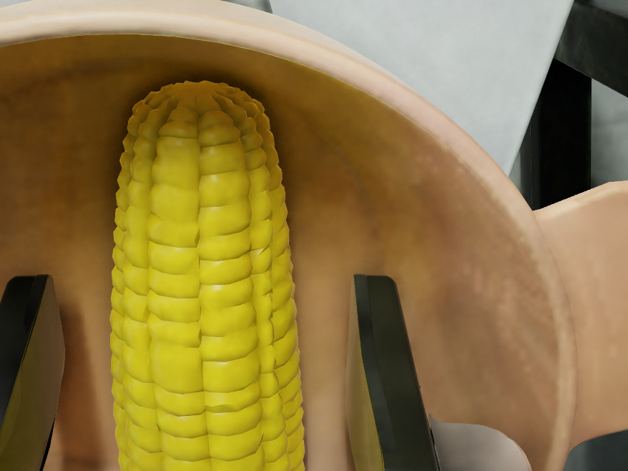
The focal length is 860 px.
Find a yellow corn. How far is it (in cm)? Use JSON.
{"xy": [213, 169], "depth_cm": 12.2}
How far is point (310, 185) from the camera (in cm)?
15.0
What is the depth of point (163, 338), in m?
0.127
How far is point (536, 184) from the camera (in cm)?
110.0
